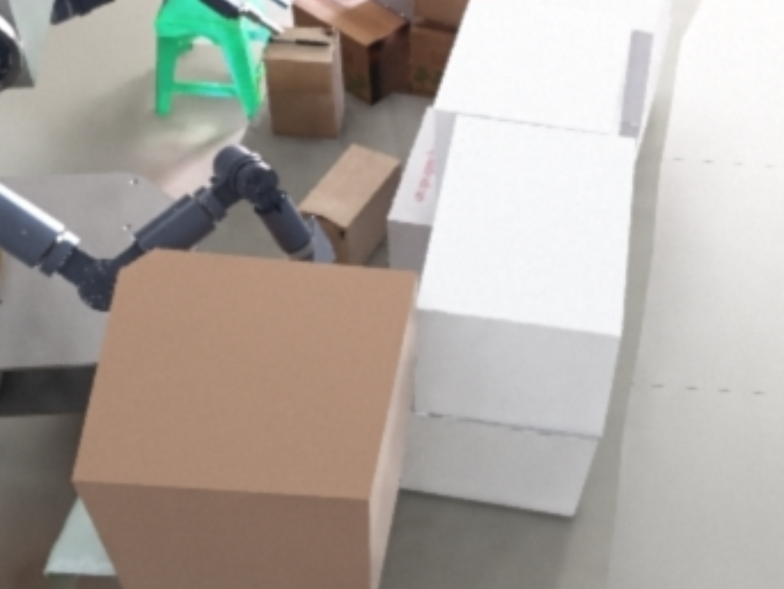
What's the actual width across the small brown cardboard box at <319, 104> (feet)?
Answer:
0.5 ft
Measured side to side, is the white carton at <526, 246> larger than 2.1 ft?
Answer:
no
For real, which is bigger: the white carton at <526, 246> or the small brown cardboard box at <319, 104>?
Answer:
the white carton
I'd like the distance from the camera to the large brown cardboard box at <278, 484>. [feet]
Answer:
5.5 ft
Depth estimate for the small brown cardboard box at <319, 104>, please. [feet]
Answer:
9.2 ft
Let me know the depth of the white carton at <526, 246>. [feet]
Answer:
6.7 ft
